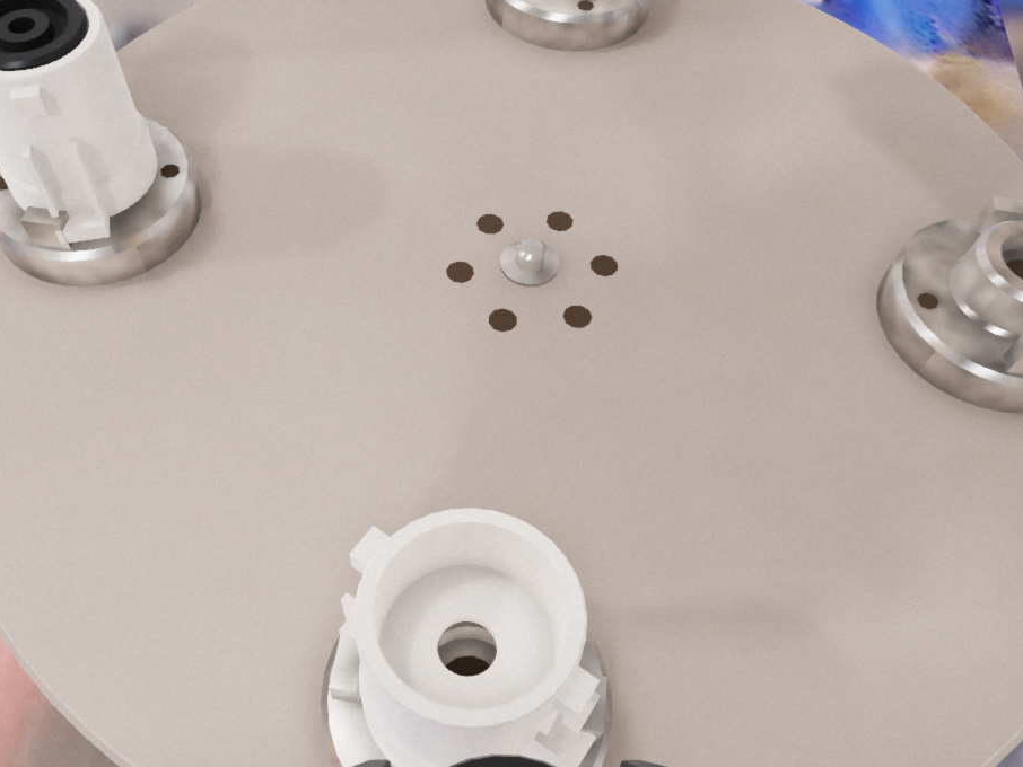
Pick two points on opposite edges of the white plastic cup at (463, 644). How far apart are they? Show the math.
True size ~ 3.3 cm
Edge pixels: (359, 652), (585, 636)
Size in the image = sqrt((585 - 359)**2 + (652 - 636)**2) = 227 px
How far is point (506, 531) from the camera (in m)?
0.142
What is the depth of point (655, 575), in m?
0.197
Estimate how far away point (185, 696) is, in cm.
18.2
